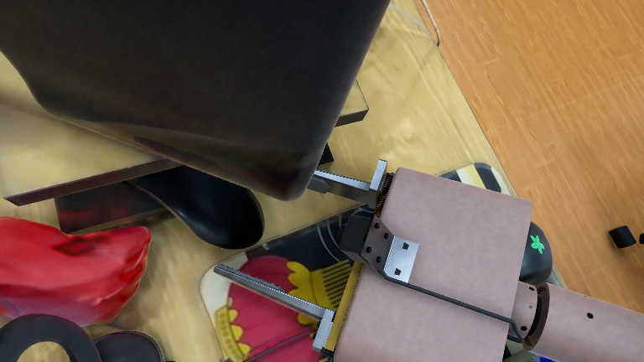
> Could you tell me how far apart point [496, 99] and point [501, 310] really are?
123.9 centimeters
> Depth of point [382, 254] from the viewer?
27.8 centimeters
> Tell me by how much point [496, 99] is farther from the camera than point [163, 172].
104.3 centimeters
